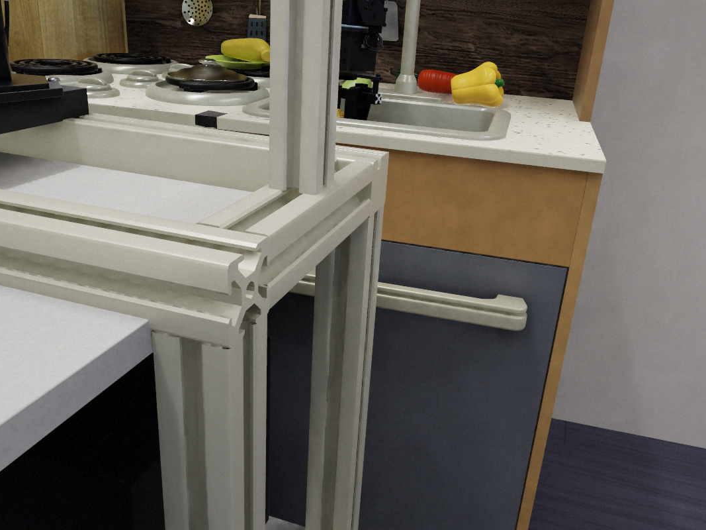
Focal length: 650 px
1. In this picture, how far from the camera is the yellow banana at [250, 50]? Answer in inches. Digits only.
35.0
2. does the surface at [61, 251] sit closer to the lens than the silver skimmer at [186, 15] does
Yes.
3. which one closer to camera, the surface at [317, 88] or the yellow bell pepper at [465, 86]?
surface at [317, 88]
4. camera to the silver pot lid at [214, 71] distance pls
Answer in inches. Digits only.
28.5
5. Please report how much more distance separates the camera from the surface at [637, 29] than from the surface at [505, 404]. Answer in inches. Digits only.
9.8
